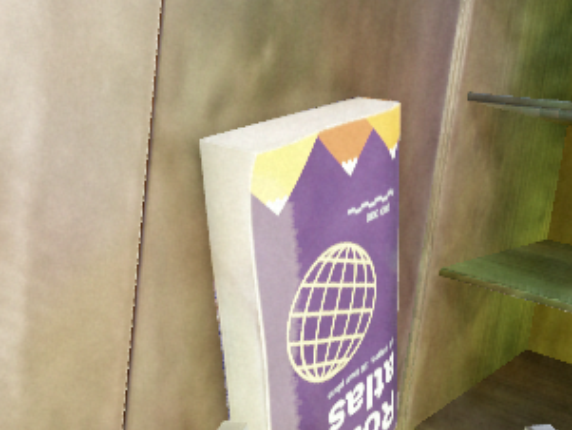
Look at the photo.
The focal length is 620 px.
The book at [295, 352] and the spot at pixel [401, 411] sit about 7 in from each other.
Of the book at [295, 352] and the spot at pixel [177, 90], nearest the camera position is the spot at pixel [177, 90].
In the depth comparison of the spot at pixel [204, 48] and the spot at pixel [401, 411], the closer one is the spot at pixel [204, 48].
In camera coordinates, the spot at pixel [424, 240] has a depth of 16 in.
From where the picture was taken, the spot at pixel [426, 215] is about 16 in away.
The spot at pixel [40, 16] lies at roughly 7 in from the camera.
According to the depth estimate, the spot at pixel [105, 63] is 8 in from the camera.
